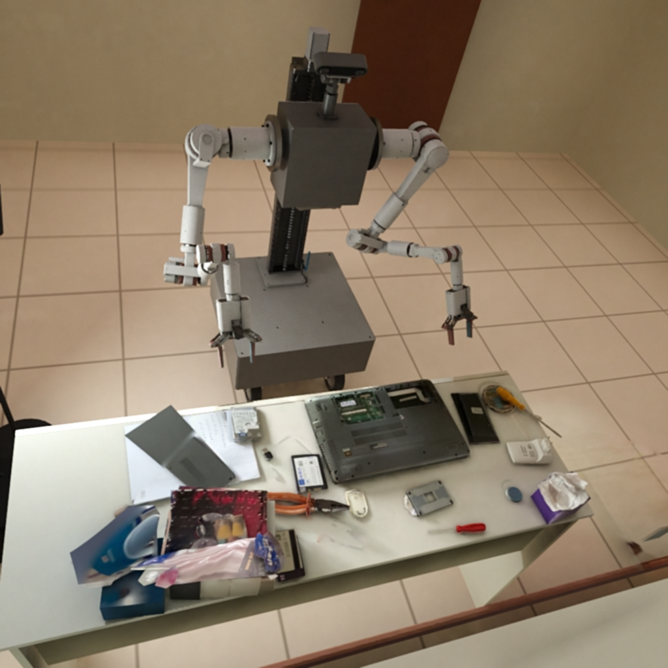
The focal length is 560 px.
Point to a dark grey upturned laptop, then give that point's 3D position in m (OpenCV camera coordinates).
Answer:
(368, 438), at (0.087, 0.267, 1.423)

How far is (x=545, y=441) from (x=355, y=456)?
1.690 ft

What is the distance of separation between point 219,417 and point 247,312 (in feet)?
0.937

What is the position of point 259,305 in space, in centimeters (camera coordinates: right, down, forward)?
(-30.0, -11.4, 223.9)

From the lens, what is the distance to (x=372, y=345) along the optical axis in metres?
2.237

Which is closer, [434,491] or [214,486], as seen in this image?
[214,486]

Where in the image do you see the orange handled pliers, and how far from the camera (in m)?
[322,504], 1.278 m

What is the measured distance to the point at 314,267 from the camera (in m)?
2.468

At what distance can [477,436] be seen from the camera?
150.2 cm

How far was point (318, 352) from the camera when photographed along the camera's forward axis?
2.160 meters

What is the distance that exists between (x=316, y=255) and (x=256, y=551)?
5.468 feet

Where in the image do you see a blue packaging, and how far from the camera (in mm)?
(115, 556), 1066 mm

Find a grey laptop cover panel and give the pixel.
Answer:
(163, 431)

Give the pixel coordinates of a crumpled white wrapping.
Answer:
[556,491]

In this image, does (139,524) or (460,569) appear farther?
(460,569)

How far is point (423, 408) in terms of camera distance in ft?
5.016

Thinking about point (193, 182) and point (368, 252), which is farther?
point (368, 252)

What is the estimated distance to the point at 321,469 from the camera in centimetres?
135.9

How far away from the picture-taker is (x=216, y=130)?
1.567 metres

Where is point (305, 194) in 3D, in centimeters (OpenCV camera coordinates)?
(-9.1, -44.5, 178.2)

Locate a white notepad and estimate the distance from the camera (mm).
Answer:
(218, 426), 1391 mm

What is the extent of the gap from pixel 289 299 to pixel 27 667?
58.76 inches

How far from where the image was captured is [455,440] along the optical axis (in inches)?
57.84
